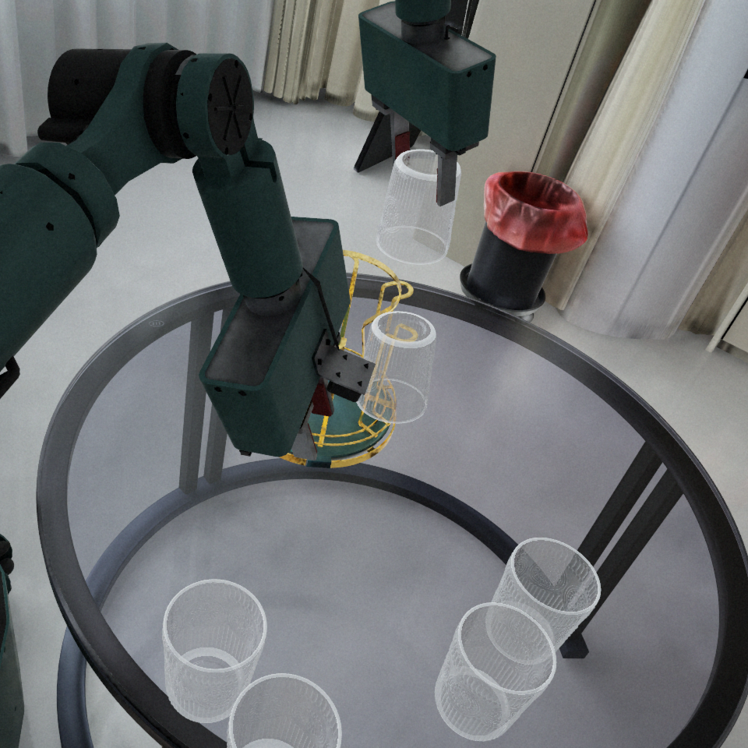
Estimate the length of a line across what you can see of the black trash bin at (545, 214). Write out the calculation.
Physical size ≈ 22.0 cm
Edges: (481, 233), (572, 250)
Size in pixels = √((572 - 481)² + (250 - 233)²) = 93 px
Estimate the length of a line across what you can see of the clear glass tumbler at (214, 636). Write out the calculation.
Physical size ≈ 11.3 cm
Edges: (214, 579), (214, 722)
Size in pixels = 722 - 579 = 143 px
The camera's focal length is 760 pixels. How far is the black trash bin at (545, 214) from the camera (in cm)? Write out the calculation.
Depth = focal length · physical size / size in pixels = 760 · 22.0 / 93 = 179.8 cm
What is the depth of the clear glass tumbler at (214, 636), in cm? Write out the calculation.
Depth = focal length · physical size / size in pixels = 760 · 11.3 / 143 = 60.1 cm
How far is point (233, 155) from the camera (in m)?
0.398
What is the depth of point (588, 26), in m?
1.654
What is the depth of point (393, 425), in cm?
90.5
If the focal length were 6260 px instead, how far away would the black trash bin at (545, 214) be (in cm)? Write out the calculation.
Depth = focal length · physical size / size in pixels = 6260 · 22.0 / 93 = 1480.9 cm
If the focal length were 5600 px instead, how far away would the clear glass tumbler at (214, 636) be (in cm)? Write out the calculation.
Depth = focal length · physical size / size in pixels = 5600 · 11.3 / 143 = 442.5 cm
